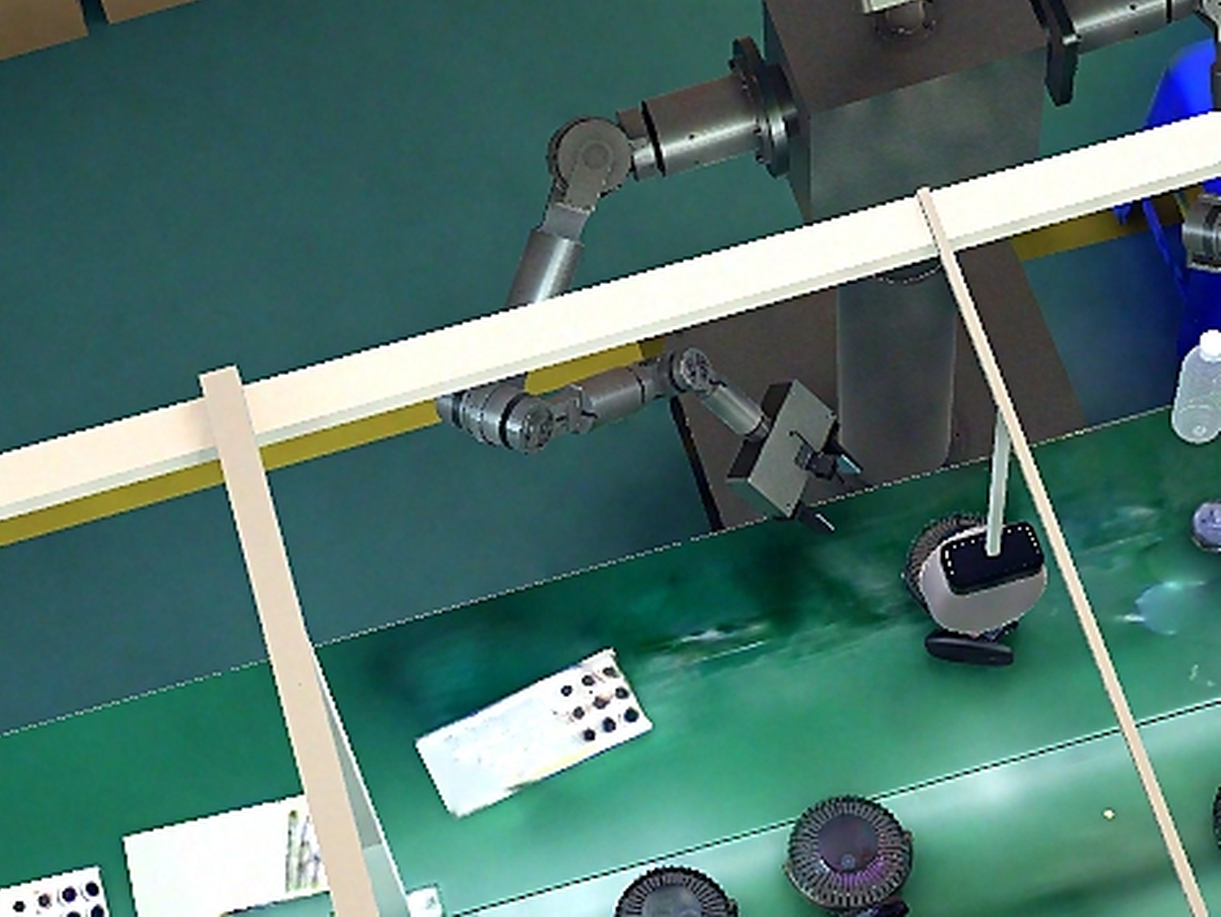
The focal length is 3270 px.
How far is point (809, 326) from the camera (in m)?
4.776
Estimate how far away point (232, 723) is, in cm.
427.6
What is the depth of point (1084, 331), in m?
5.181
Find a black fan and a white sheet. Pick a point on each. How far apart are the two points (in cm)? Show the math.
Black fan: at (843, 879), depth ≈ 403.5 cm
White sheet: at (588, 718), depth ≈ 421.3 cm
Difference in the image plane ≈ 35.4 cm
Depth difference = 421.3 - 403.5 = 17.8 cm
Distance = √(difference in the image plane² + depth difference²) = √(35.4² + 17.8²) = 39.6 cm
